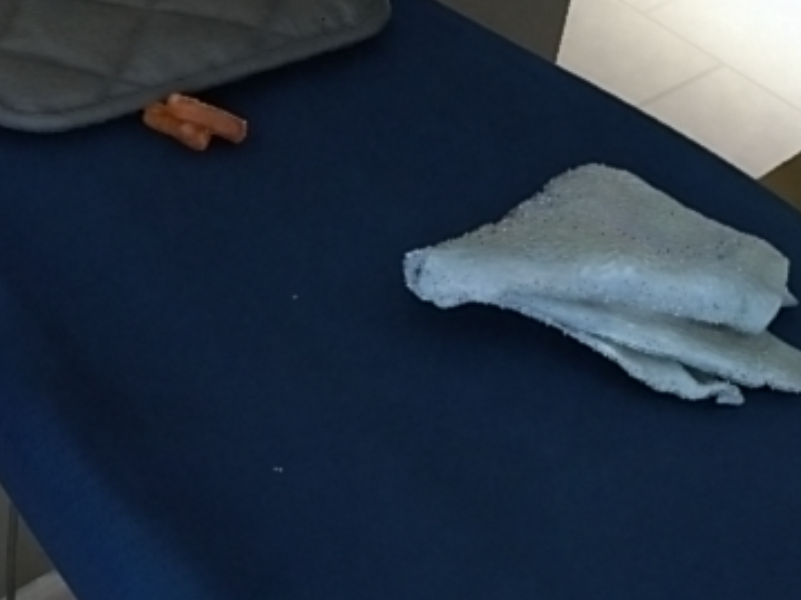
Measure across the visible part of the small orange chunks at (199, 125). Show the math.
Real size ≈ 3.9 cm
Edge pixels: (150, 105), (239, 142)
Size in the image = √((239 − 150)² + (142 − 105)²) = 96 px
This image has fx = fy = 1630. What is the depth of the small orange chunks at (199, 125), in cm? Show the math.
Depth = focal length × real size ÷ size in the image = 1630 × 3.9 ÷ 96 = 66.2 cm
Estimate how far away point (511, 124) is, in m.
0.693
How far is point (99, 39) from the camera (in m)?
0.681
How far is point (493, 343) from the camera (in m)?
0.593
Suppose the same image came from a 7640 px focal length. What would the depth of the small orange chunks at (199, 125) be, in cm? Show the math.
Depth = focal length × real size ÷ size in the image = 7640 × 3.9 ÷ 96 = 310.4 cm
